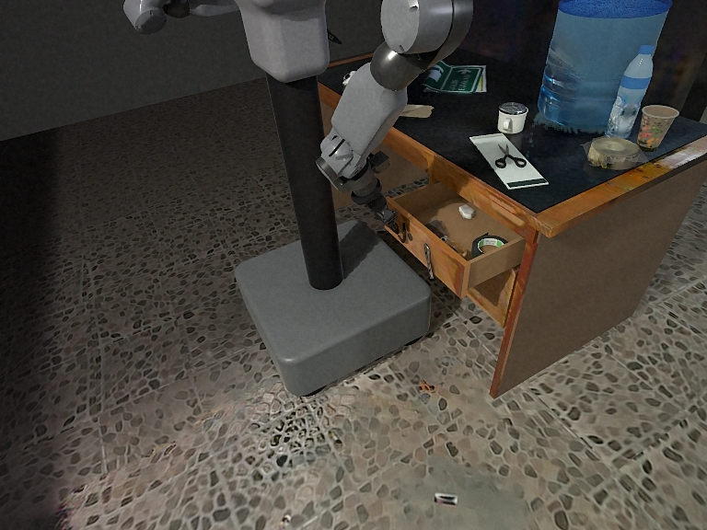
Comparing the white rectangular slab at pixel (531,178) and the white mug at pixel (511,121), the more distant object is the white mug.
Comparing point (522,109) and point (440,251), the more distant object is point (522,109).
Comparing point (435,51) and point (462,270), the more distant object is point (462,270).
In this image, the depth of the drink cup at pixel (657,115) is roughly 104.1 centimeters.
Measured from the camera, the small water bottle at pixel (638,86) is 106.5 centimeters away.
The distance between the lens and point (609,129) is 116.3 centimeters.
